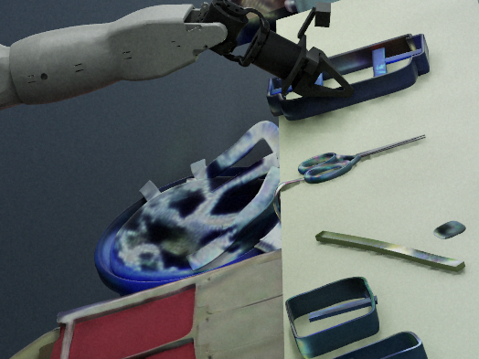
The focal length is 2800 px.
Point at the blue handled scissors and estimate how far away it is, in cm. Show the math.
Position in the image: (306, 170)
Edges: (302, 174), (424, 134)
Size in pixels = √((424 - 302)² + (174 - 134)²) = 128 px
Physical size ≈ 18.2 cm
Distance from the camera = focal length · physical size / size in pixels = 2800 · 18.2 / 128 = 398.1 cm
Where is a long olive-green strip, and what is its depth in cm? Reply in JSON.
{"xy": [356, 243], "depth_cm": 367.9}
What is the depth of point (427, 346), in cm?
335.7
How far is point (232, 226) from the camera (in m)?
5.818
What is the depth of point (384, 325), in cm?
344.7
